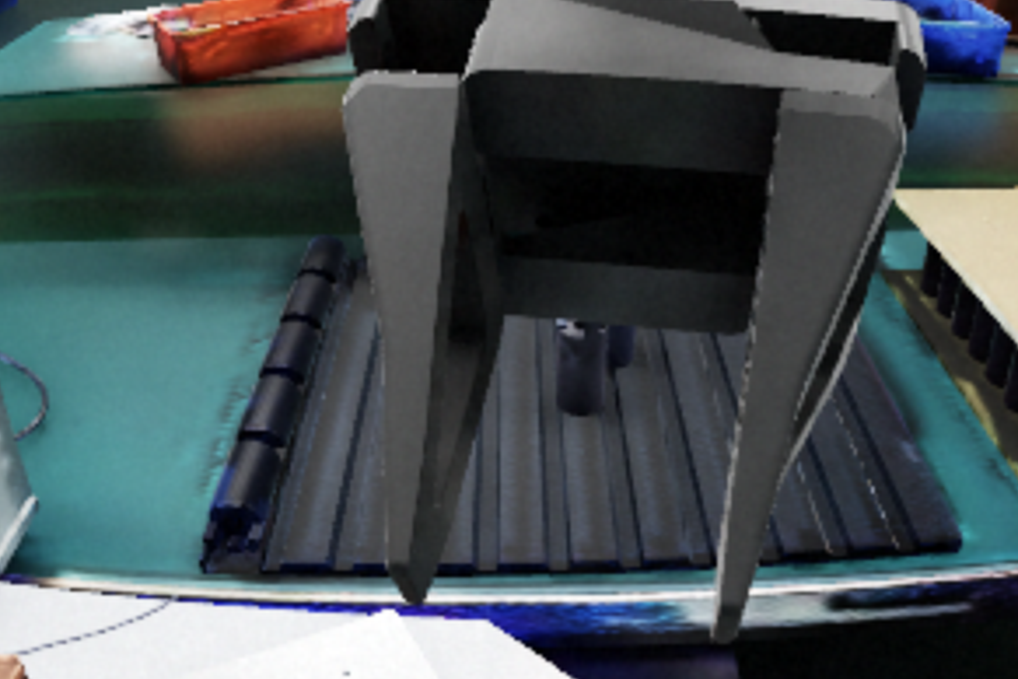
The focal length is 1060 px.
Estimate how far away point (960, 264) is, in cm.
61.3
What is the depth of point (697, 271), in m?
0.198
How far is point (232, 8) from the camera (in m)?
1.342
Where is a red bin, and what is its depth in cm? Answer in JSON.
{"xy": [204, 36], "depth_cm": 119.8}
